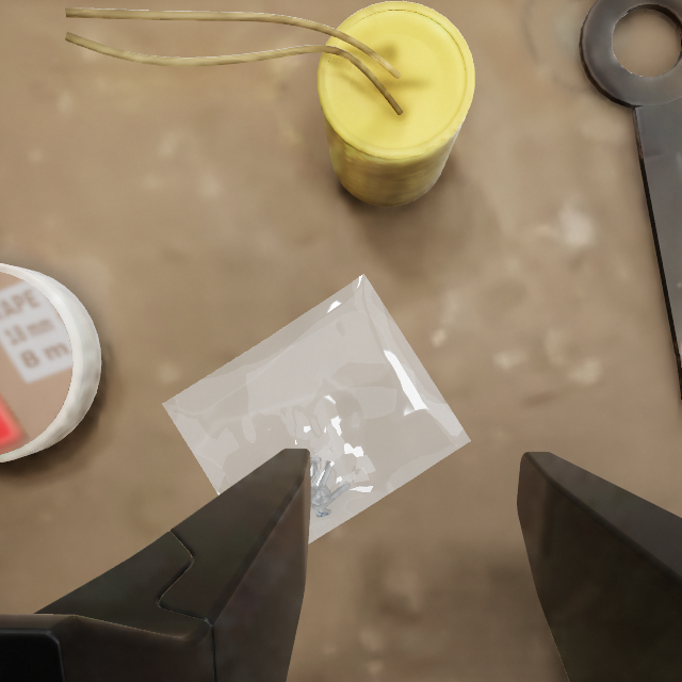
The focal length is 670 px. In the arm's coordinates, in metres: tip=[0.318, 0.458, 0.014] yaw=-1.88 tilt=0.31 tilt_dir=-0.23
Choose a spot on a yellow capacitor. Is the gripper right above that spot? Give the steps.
Yellow capacitor: at (409, 119)
Where the gripper would land: (391, 416)
Offset right in the picture ~ 0.002 m
Offset up in the picture ~ 0.073 m
Picture right, in the arm's axes = (cos(yaw), sin(yaw)) = (cos(-1.88), sin(-1.88)) = (-0.304, -0.953)
Picture up, in the arm's axes = (-sin(yaw), cos(yaw)) = (0.953, -0.304)
Move = offset right * picture right + offset up * picture up = 0.002 * (-0.304, -0.953) + 0.073 * (0.953, -0.304) = (0.069, -0.024) m
Target = tip + move = (0.318, 0.458) + (0.069, -0.024) = (0.387, 0.434) m
Length of the move = sqrt(0.069**2 + (-0.024)**2) = 0.073 m
Lined up (within 0.02 m)? 0.073 >= 0.02, so no
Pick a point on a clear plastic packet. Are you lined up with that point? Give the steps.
Clear plastic packet: at (298, 394)
Where the gripper would land: (391, 416)
Offset right in the picture ~ -0.028 m
Offset up in the picture ~ 0.007 m
Picture right, in the arm's axes = (cos(yaw), sin(yaw)) = (cos(-1.88), sin(-1.88)) = (-0.304, -0.953)
Picture up, in the arm's axes = (-sin(yaw), cos(yaw)) = (0.953, -0.304)
Move = offset right * picture right + offset up * picture up = -0.028 * (-0.304, -0.953) + 0.007 * (0.953, -0.304) = (0.015, 0.025) m
Target = tip + move = (0.318, 0.458) + (0.015, 0.025) = (0.333, 0.483) m
Length of the move = sqrt(0.015**2 + 0.025**2) = 0.029 m
Lined up (within 0.02 m)? 0.029 >= 0.02, so no
